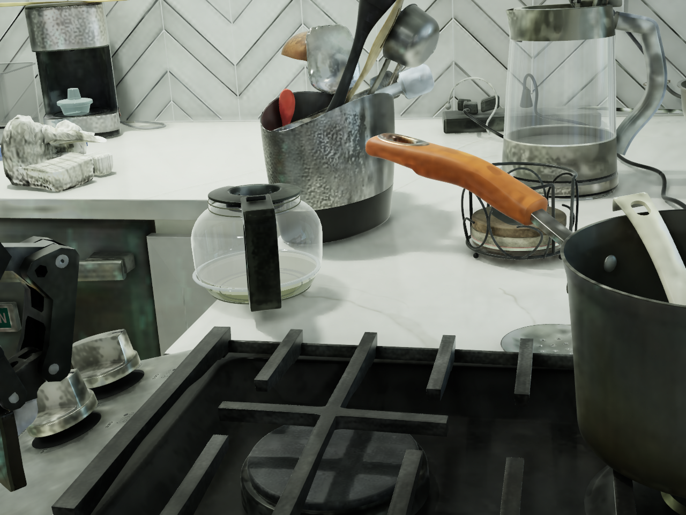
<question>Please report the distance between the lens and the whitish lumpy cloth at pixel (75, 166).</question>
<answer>~53.7 inches.</answer>
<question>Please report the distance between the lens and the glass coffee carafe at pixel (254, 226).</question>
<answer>~30.4 inches.</answer>
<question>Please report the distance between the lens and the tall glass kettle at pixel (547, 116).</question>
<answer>~44.8 inches.</answer>
